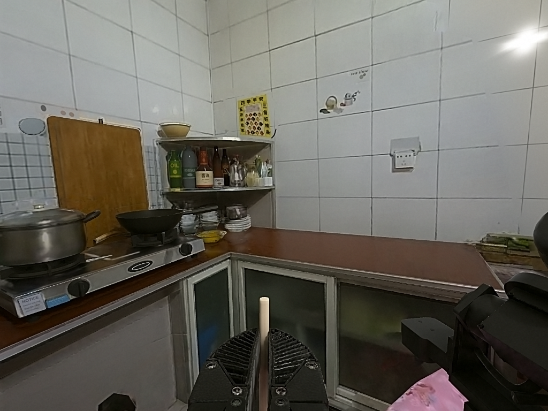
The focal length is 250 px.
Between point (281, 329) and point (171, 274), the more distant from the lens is point (281, 329).
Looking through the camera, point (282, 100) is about 174.1 centimetres away.
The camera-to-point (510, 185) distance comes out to 121.2 centimetres.
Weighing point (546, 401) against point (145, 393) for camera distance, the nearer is point (546, 401).
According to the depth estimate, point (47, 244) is 83.1 centimetres from the camera.
